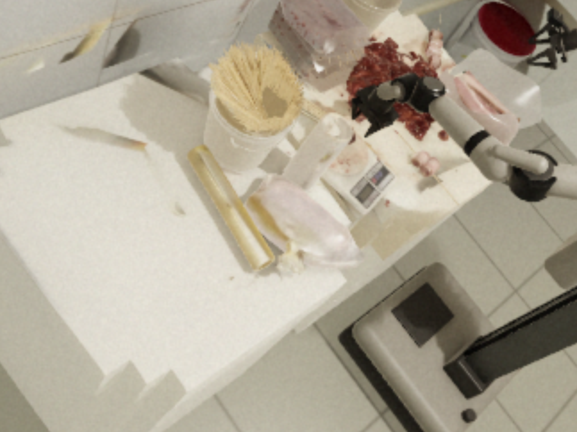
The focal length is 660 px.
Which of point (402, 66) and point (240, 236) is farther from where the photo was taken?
point (402, 66)

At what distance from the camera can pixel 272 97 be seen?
1458 millimetres

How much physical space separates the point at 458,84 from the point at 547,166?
69.9cm

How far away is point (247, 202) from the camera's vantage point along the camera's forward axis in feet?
4.743

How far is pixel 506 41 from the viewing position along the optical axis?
2906 mm

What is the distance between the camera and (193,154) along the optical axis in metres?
1.436

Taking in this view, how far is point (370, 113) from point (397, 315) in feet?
2.864

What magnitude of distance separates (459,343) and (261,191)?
3.606ft

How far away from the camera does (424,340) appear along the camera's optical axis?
7.091 ft

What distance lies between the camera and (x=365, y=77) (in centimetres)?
175.6

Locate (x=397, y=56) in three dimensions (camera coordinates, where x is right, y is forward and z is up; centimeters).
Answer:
(30.8, 184.9, 45.3)

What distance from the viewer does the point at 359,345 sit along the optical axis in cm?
214.7

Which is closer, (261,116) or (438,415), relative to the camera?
(261,116)

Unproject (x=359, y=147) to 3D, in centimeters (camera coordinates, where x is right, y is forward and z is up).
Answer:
(17.8, 163.7, 17.1)

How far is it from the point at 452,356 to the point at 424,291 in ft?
0.752

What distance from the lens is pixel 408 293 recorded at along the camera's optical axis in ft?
7.336

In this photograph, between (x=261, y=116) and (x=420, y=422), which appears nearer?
(x=261, y=116)
